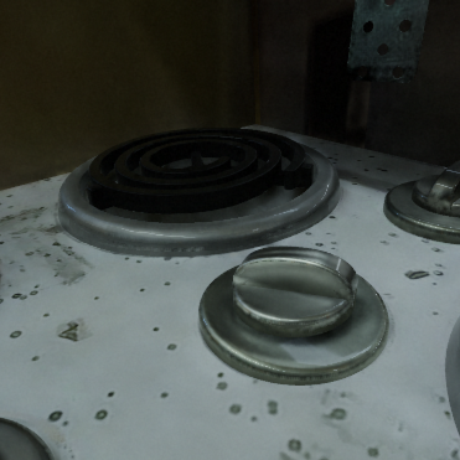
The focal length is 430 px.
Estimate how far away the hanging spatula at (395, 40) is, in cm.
16.6
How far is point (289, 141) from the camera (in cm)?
22.0
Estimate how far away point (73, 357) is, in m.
0.114
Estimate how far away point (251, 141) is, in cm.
22.8
